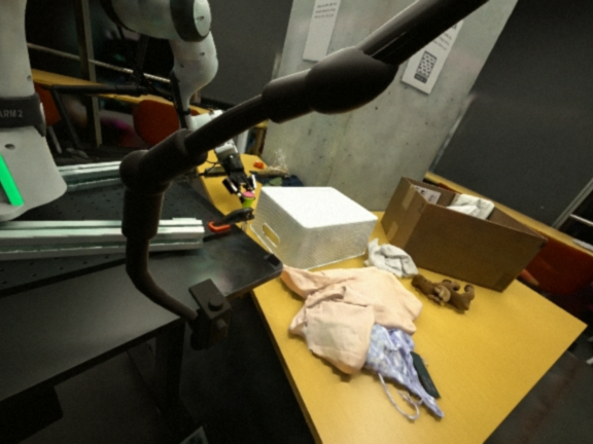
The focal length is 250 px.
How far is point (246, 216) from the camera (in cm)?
56.1
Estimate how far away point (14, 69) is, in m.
0.292
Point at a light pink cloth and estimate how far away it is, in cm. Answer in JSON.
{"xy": [344, 306], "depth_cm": 55.5}
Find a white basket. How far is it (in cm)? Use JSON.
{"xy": [322, 216], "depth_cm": 77.9}
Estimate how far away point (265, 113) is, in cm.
12.8
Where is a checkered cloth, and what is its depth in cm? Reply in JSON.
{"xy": [397, 346], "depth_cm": 54.6}
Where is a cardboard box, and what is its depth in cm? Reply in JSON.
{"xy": [446, 243], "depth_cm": 93.8}
